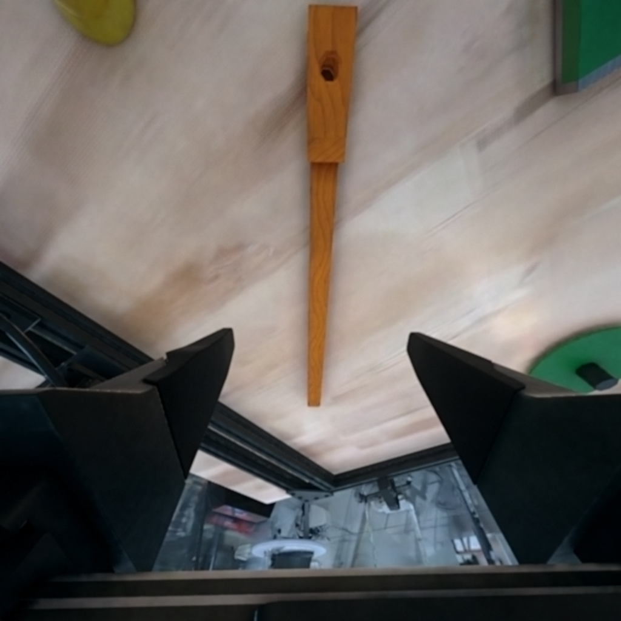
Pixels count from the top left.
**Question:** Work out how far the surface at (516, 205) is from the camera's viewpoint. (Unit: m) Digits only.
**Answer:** 0.152

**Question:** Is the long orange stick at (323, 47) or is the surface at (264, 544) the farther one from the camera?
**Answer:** surface at (264, 544)

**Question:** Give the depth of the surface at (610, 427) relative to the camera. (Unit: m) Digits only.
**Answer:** 0.042

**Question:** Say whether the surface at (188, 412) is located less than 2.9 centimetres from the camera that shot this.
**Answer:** no

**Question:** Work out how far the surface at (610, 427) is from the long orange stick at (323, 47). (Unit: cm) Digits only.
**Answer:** 14.1

